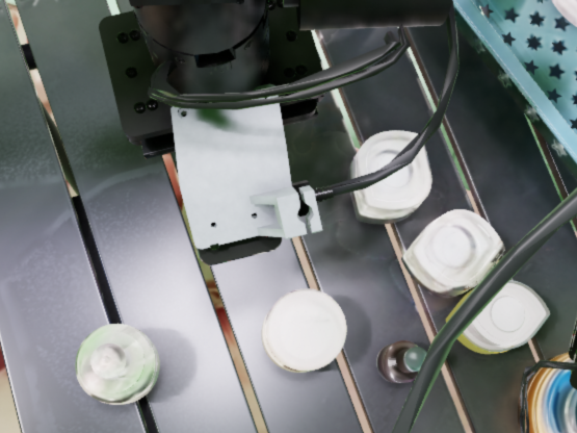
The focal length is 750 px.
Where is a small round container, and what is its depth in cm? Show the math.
Location: (145, 387)
Edge pixels: (88, 336), (146, 394)
Span in pixels = sqrt((146 - 88)^2 + (394 - 336)^2) = 82 px
Physical span ≈ 4.9 cm
Depth = focal length * physical span / span in pixels = 750 * 4.9 / 82 = 44.8 cm
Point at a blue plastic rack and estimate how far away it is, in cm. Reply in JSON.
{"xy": [528, 85], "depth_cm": 46.4}
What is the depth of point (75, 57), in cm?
51.0
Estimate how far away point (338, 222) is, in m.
0.513
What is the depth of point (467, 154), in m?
0.535
